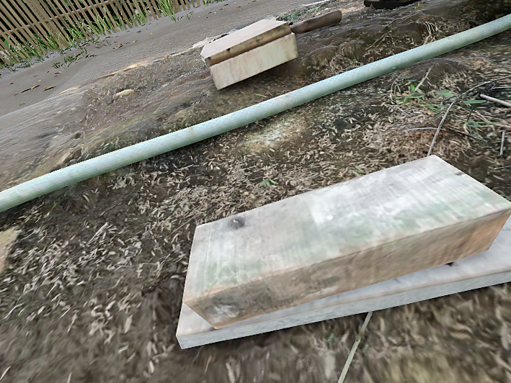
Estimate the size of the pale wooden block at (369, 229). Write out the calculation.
True size ≈ 18.6 cm
Edge pixels: (185, 284), (495, 192)
Apparent size = √((495 − 185)² + (284 − 192)²) = 323 px
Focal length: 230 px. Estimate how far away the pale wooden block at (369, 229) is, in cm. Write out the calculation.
Distance from the camera = focal length × true size ÷ apparent size = 230 × 18.6 ÷ 323 = 13.2 cm
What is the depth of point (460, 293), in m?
0.150
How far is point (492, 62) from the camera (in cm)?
37.1
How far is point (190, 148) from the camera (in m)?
0.362
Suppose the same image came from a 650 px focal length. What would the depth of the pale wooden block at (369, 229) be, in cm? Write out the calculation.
Distance from the camera = focal length × true size ÷ apparent size = 650 × 18.6 ÷ 323 = 37.4 cm
